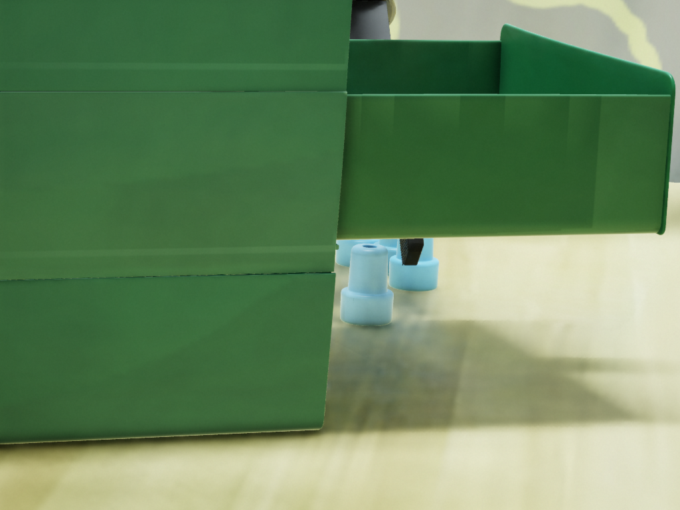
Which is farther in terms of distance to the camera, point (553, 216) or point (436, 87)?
point (436, 87)

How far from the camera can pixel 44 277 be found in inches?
41.12

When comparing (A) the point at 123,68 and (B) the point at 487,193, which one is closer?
(A) the point at 123,68

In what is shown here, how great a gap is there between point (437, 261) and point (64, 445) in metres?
0.377

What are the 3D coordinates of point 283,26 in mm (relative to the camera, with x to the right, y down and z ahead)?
(-23, -93, 1058)

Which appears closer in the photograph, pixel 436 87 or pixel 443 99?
pixel 443 99

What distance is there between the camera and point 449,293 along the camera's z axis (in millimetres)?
1388

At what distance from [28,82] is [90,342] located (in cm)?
11.0

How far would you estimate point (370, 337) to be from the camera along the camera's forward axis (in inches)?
50.28

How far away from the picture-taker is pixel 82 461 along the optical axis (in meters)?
1.040

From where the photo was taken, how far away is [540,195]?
1116 millimetres

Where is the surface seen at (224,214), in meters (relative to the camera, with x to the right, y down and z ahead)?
(-0.047, -0.017, 1.064)

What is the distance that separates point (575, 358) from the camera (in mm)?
1256

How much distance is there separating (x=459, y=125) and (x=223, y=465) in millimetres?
177

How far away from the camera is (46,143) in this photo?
40.68 inches

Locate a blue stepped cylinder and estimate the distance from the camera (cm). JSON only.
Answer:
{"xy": [378, 307], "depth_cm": 129.9}

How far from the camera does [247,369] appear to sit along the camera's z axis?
42.57 inches

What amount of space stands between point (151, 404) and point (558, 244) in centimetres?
51.4
